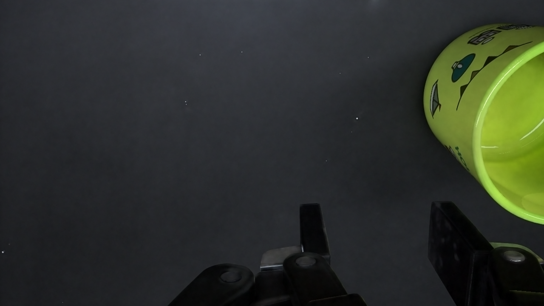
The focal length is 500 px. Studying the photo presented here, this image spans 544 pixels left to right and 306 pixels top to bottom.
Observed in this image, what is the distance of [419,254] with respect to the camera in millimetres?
339

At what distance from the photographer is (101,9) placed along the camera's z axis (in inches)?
11.82

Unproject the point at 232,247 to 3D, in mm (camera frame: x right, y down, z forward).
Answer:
(-27, 66, 344)

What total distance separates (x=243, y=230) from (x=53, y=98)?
0.495 ft

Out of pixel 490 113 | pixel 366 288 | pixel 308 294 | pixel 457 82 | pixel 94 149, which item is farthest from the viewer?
pixel 366 288

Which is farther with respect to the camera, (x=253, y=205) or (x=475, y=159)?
(x=253, y=205)

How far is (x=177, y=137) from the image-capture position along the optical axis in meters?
0.322

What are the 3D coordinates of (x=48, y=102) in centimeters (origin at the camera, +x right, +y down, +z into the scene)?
(-14.3, -3.2, 31.9)

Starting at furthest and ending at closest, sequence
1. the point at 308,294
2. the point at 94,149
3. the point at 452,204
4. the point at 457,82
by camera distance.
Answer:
the point at 94,149, the point at 457,82, the point at 452,204, the point at 308,294

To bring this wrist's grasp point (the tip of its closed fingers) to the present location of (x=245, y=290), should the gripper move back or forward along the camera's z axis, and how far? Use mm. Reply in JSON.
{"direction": "back", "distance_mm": 56}

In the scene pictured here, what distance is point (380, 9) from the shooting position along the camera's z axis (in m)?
0.293

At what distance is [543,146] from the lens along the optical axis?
293 millimetres

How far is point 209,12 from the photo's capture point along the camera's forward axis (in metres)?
0.298

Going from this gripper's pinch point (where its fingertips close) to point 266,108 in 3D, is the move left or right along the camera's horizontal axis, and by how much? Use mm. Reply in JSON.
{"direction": "left", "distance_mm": 38}

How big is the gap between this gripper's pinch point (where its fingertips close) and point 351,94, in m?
0.153

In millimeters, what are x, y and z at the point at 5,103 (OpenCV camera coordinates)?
(-172, -32, 321)

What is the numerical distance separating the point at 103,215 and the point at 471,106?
24.6cm

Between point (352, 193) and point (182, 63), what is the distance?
0.452ft

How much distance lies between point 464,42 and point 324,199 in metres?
0.129

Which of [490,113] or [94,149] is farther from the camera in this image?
[94,149]

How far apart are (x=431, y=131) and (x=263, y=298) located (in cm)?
22.5

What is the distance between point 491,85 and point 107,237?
0.263m

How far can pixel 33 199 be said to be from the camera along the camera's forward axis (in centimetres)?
34.0

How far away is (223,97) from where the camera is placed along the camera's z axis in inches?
12.32

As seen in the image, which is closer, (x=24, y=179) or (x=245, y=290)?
(x=245, y=290)

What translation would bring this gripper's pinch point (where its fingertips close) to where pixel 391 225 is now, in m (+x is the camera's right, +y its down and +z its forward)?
(0.045, 0.023, 0.164)

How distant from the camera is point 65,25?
0.304 m
